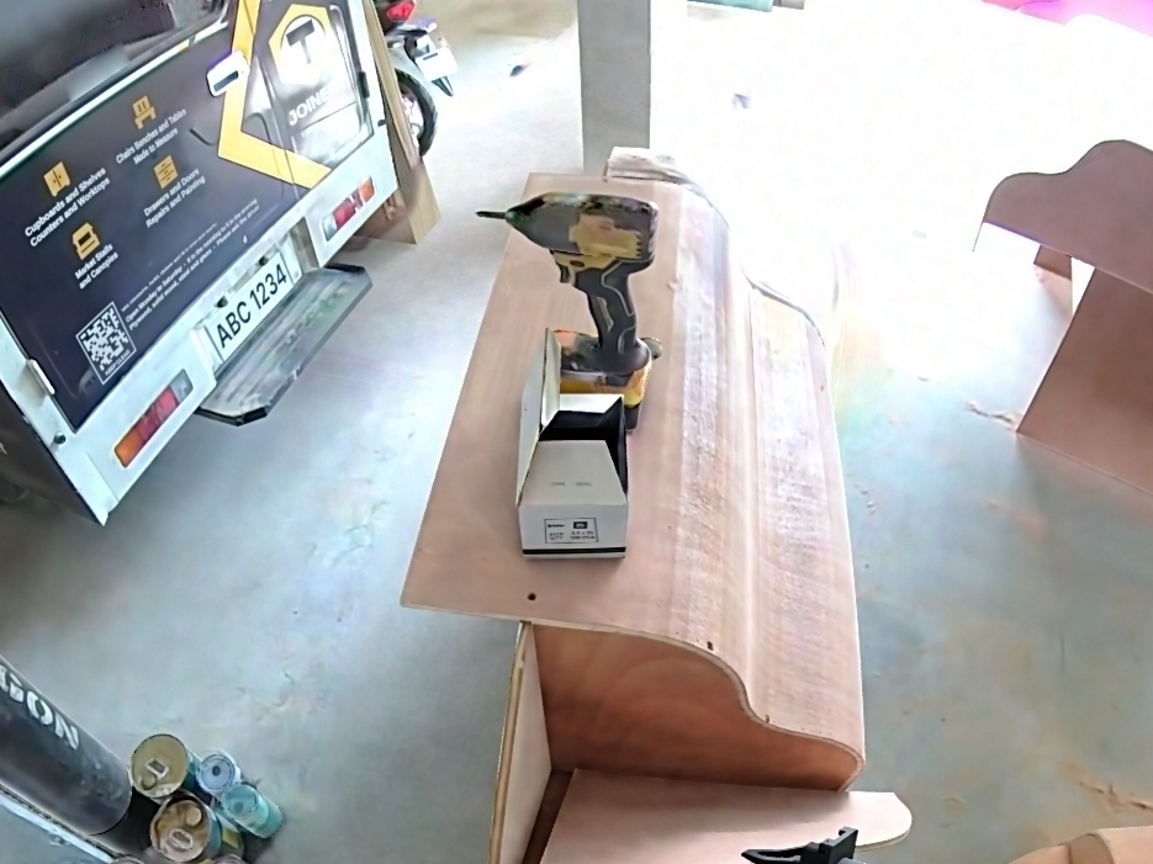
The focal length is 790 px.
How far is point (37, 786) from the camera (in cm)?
131.0
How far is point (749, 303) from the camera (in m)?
1.185
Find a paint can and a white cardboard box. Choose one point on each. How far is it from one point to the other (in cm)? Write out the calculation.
Paint can: pixel (167, 833), depth ≈ 152.5 cm
White cardboard box: pixel (587, 492), depth ≈ 63.8 cm
Gap in the image plane ≈ 117.9 cm
Depth gap = 152.5 - 63.8 = 88.7 cm
Straight-line distance = √(gap in the image plane² + depth gap²) = √(117.9² + 88.7²) = 147.5 cm
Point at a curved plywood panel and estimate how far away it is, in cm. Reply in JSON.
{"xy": [664, 835], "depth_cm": 73.1}
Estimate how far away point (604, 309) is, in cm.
70.6
